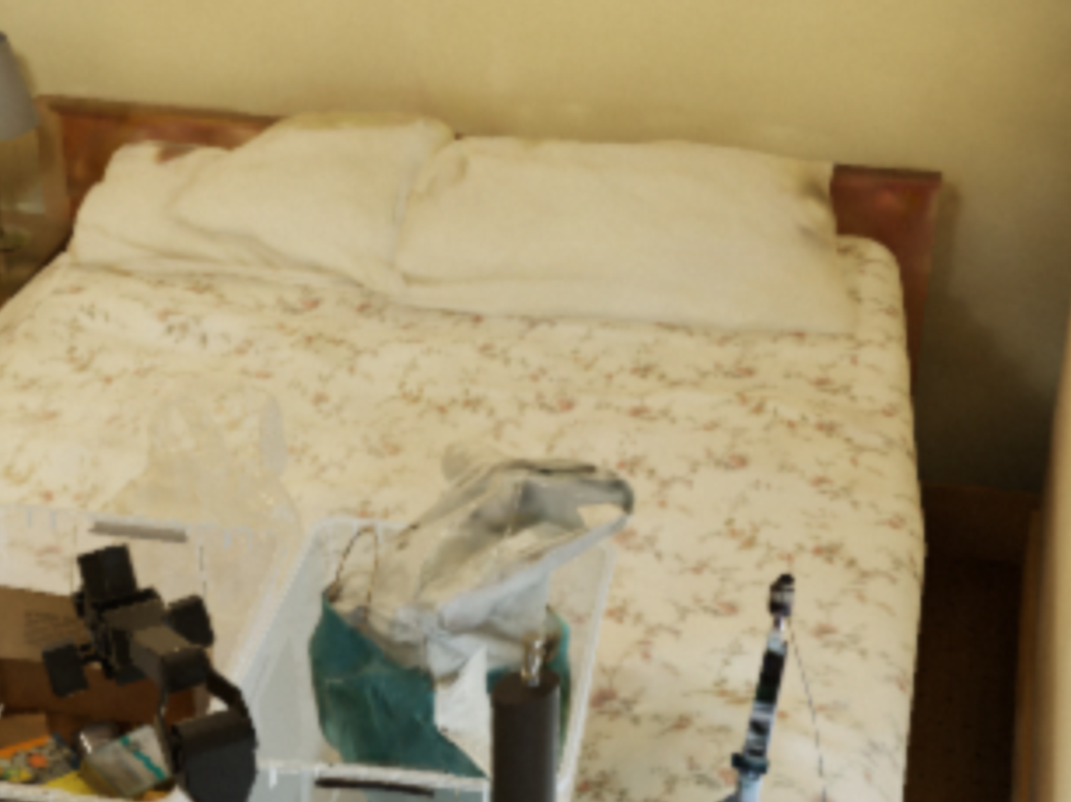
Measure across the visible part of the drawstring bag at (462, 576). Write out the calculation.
Real size ≈ 29.0 cm
Opposite edges: (406, 665), (539, 455)
Apparent size = √((539 − 406)² + (665 − 455)²) = 249 px
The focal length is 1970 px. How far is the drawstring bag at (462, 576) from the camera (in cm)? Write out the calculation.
Distance from the camera = focal length × real size / apparent size = 1970 × 29.0 / 249 = 229.4 cm
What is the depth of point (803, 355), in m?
3.43
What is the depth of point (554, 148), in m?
3.66
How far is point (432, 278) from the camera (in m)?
3.53
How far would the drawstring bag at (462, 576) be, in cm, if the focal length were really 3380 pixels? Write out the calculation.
Distance from the camera = focal length × real size / apparent size = 3380 × 29.0 / 249 = 393.7 cm
